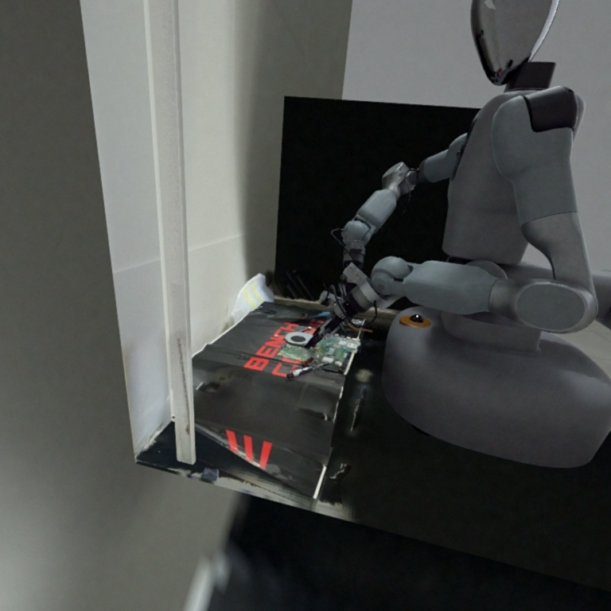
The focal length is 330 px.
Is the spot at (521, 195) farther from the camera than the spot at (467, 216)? no
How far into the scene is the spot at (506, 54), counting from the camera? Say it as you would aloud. seventy-two centimetres
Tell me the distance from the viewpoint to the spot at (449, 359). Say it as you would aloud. seventy-nine centimetres
